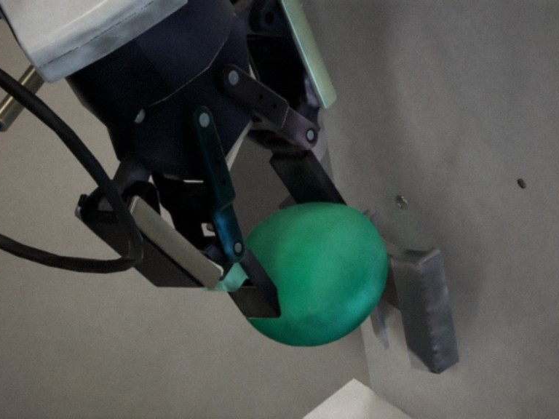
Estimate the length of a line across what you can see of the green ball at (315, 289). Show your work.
True size ≈ 6.3 cm
Edges: (314, 346), (318, 201)
Size in pixels = √((318 − 314)² + (346 − 201)²) = 145 px
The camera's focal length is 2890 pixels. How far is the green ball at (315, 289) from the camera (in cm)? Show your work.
Distance from the camera = focal length × true size / size in pixels = 2890 × 6.3 / 145 = 125.6 cm
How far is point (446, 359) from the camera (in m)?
1.37
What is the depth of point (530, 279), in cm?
128.7
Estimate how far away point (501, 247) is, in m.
1.29
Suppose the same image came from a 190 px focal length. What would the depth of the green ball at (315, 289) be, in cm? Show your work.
Distance from the camera = focal length × true size / size in pixels = 190 × 6.3 / 145 = 8.3 cm
